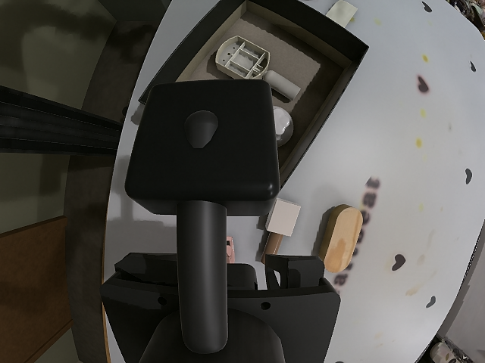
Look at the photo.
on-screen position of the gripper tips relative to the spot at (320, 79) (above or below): below
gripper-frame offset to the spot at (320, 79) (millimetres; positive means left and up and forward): -111, 193, 89
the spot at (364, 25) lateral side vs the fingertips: right
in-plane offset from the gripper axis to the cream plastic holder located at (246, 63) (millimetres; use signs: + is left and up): -16, 205
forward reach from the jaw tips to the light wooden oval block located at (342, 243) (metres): 0.07
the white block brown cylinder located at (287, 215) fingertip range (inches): 4
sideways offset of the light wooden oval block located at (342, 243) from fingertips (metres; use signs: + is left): -0.13
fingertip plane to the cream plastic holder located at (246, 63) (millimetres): 79
